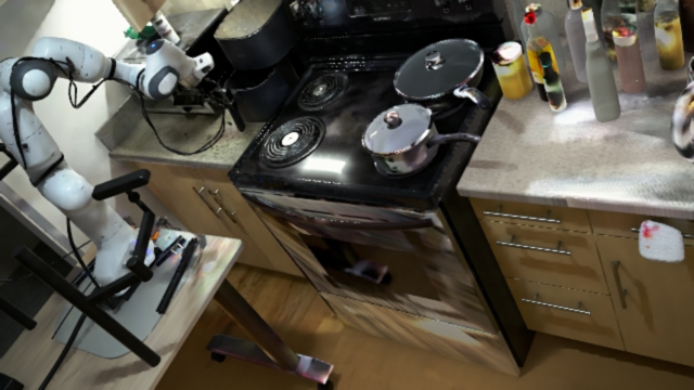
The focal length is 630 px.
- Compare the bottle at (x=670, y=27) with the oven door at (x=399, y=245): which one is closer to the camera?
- the bottle
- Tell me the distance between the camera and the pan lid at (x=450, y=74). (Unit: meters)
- ~1.73 metres
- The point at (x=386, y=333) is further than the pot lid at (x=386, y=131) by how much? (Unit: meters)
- ~0.78 metres
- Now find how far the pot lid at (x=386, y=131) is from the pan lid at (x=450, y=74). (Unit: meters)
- ~0.26 metres
